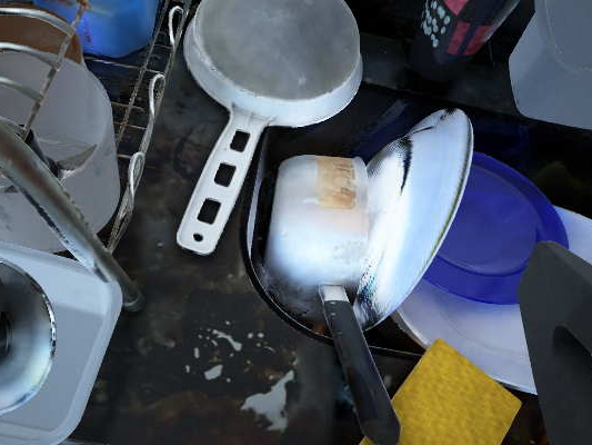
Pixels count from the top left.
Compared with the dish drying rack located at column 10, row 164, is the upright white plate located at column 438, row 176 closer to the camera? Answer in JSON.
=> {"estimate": false}
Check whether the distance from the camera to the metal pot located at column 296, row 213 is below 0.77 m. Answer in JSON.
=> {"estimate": true}
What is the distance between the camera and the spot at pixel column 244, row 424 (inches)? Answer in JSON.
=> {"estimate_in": 15.2}
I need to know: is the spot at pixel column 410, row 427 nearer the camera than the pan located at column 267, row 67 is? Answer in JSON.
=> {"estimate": true}
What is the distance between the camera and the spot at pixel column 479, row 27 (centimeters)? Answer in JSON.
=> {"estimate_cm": 49.5}
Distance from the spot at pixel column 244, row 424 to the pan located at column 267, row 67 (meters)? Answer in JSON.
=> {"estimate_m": 0.296}
